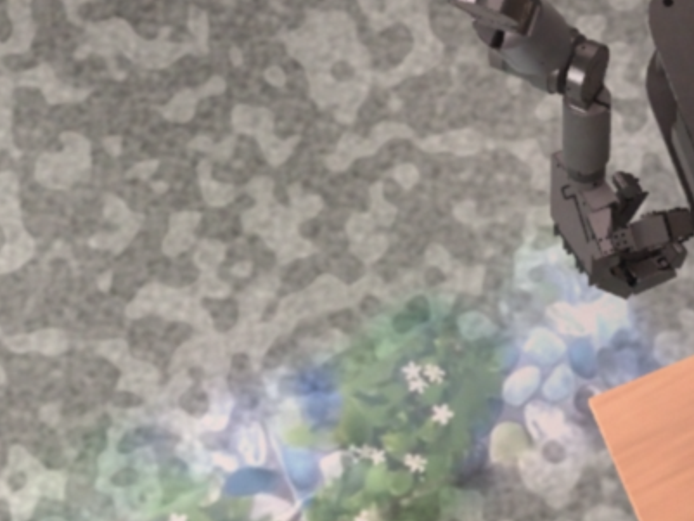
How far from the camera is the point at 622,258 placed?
4.527 meters

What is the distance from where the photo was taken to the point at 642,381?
160.52 inches

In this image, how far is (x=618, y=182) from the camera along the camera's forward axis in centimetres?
447.8

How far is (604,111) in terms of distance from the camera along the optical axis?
4300 mm

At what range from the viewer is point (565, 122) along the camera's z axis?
4.322 meters

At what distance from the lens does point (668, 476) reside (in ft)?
13.255

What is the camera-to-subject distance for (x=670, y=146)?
473.0 cm

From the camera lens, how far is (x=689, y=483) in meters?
4.037

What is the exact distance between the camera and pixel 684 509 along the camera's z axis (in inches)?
158.56
